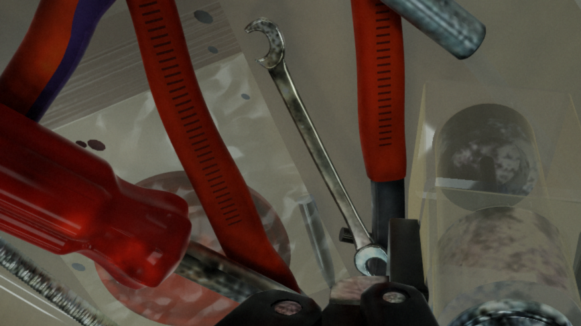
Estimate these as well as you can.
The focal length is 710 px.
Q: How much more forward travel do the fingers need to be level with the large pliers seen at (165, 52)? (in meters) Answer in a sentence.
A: The approach-axis offset between the TCP and the large pliers seen at (165, 52) is 0.015m.
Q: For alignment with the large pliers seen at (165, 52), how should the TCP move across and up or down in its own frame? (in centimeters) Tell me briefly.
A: Move 8.0cm to the left and 4.6cm up.
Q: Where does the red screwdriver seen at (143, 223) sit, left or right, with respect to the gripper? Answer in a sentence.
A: The red screwdriver seen at (143, 223) lies to the gripper's left.
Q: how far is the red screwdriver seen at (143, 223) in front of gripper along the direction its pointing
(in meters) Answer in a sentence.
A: The axial distance from the jaws to the red screwdriver seen at (143, 223) is 0.008m.
